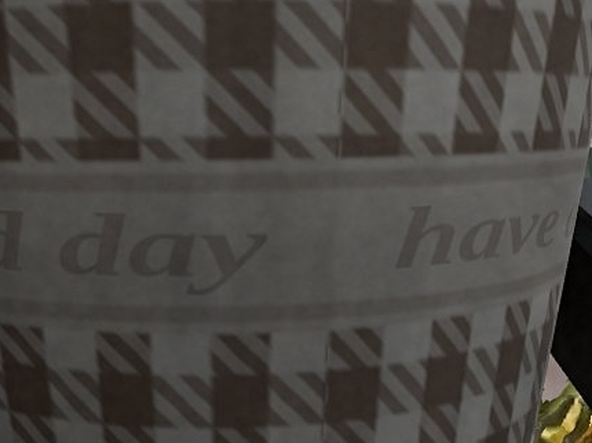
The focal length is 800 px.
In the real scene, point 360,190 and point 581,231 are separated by four centimetres, point to point.
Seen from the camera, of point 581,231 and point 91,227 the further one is point 581,231.
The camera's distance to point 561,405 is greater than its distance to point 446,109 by twenty-four centimetres.
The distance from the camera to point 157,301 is four centimetres.
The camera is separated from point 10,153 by four centimetres.
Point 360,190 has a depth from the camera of five centimetres.
